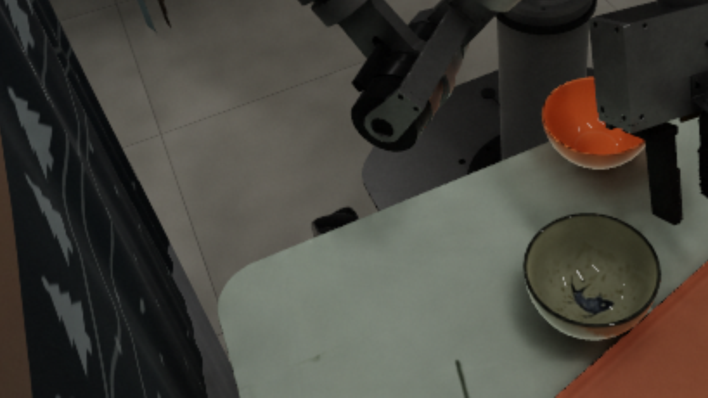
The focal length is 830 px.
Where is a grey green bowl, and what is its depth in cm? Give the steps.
Pixel: (561, 272)
Opposite edges: (543, 226), (638, 321)
Size in the image = sqrt((638 - 543)^2 + (321 - 226)^2) = 134 px
Real size: about 11.6 cm
Distance = focal length * real size / size in the image = 830 * 11.6 / 134 = 71.9 cm
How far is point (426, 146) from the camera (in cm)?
146.9
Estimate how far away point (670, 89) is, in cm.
62.4
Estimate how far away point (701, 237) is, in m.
0.783
